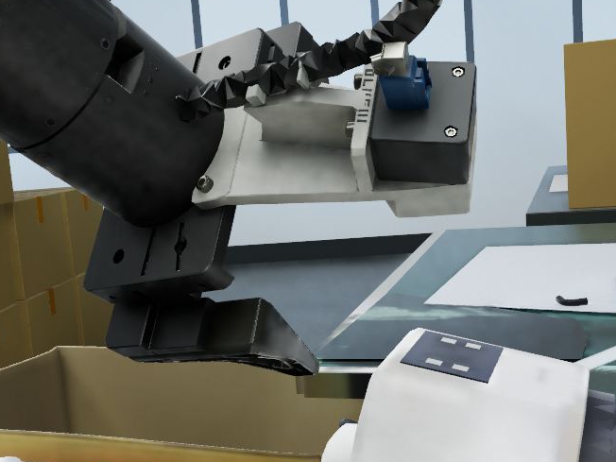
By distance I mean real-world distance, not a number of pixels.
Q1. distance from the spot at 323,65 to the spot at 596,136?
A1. 2094mm.

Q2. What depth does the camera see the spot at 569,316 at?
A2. 1143mm.

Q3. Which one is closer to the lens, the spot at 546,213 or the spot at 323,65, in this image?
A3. The spot at 323,65.

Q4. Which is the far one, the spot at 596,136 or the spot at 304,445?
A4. The spot at 596,136.

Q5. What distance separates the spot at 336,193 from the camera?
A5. 292mm.

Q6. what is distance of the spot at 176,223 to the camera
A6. 311mm.

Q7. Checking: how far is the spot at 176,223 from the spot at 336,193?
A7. 59mm.

